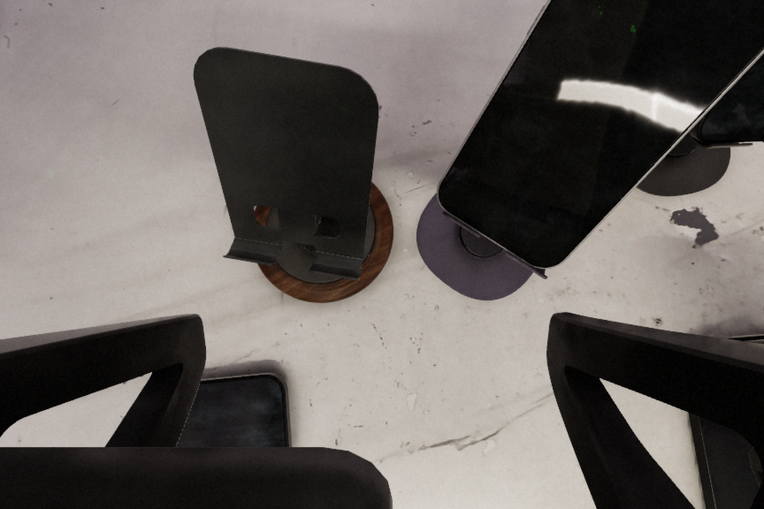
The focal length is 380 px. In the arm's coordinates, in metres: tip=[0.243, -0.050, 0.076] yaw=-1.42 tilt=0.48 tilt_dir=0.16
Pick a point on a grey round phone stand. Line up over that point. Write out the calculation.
Grey round phone stand: at (462, 267)
Where the gripper would land: (377, 320)
Error right in the picture ≈ 0.056 m
Error up in the picture ≈ 0.035 m
Picture right, in the arm's axes = (cos(yaw), sin(yaw)) = (cos(-1.42), sin(-1.42)) = (0.150, -0.989)
Picture up, in the arm's axes = (-sin(yaw), cos(yaw)) = (0.989, 0.150)
Move = error right × picture right + error up × picture up = 0.056 × (0.150, -0.989) + 0.035 × (0.989, 0.150) = (0.043, -0.050) m
Target = tip + move = (0.243, -0.050) + (0.043, -0.050) = (0.286, -0.100) m
Distance to move = √(0.043² + (-0.050)²) = 0.066 m
Lined up before the move (within 0.02 m)? 0.066 ≥ 0.02, so no
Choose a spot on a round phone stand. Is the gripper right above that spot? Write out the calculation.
Round phone stand: at (313, 193)
Where the gripper would land: (377, 320)
Error right in the picture ≈ -0.028 m
Error up in the picture ≈ 0.058 m
Picture right, in the arm's axes = (cos(yaw), sin(yaw)) = (cos(-1.42), sin(-1.42)) = (0.150, -0.989)
Picture up, in the arm's axes = (-sin(yaw), cos(yaw)) = (0.989, 0.150)
Move = error right × picture right + error up × picture up = -0.028 × (0.150, -0.989) + 0.058 × (0.989, 0.150) = (0.053, 0.036) m
Target = tip + move = (0.243, -0.050) + (0.053, 0.036) = (0.296, -0.014) m
Distance to move = √(0.053² + 0.036²) = 0.064 m
Lined up (within 0.02 m)? 0.064 ≥ 0.02, so no
